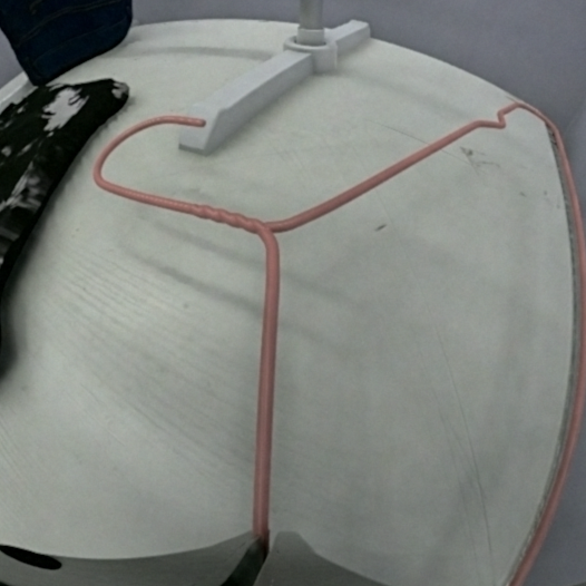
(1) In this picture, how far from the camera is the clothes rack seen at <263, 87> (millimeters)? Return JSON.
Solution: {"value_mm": 204}
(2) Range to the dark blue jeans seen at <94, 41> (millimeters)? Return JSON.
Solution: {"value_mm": 324}
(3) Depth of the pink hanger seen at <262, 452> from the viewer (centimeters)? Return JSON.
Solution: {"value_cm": 6.6}
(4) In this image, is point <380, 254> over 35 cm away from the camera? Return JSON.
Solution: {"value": false}
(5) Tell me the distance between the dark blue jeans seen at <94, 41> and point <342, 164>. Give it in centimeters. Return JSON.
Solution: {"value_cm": 52.3}
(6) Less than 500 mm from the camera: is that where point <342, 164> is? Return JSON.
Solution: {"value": true}
